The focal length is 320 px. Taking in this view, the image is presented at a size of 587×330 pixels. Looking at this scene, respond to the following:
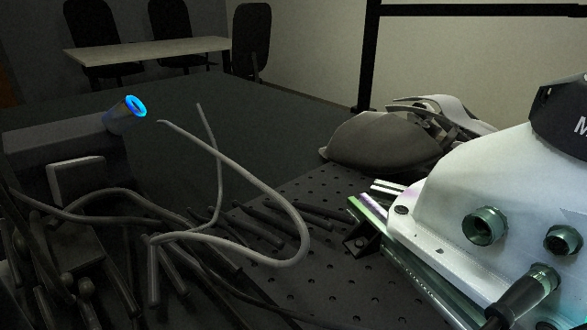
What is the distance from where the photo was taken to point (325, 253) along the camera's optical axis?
321mm

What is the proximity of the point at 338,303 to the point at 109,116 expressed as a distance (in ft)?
1.043

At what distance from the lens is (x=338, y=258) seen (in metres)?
0.314

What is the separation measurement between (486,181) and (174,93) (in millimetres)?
785

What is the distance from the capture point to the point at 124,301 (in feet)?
0.838

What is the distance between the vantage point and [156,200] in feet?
1.389

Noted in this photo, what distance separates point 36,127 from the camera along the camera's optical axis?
1.235ft

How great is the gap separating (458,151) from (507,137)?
38 millimetres

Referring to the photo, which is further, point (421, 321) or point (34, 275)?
point (34, 275)

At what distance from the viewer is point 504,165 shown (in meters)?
0.215

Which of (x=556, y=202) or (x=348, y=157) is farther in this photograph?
(x=348, y=157)

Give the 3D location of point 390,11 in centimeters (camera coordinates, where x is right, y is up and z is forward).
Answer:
(17.9, 28.5, 59.9)

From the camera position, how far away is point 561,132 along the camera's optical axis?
0.188 m

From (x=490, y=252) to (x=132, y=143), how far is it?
0.560 metres

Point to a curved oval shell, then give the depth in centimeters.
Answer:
[371, 132], 43.8 centimeters

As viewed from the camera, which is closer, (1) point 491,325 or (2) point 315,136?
(1) point 491,325

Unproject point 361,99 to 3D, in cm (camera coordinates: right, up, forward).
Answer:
(14.4, 13.8, 68.2)

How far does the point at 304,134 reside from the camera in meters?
0.608
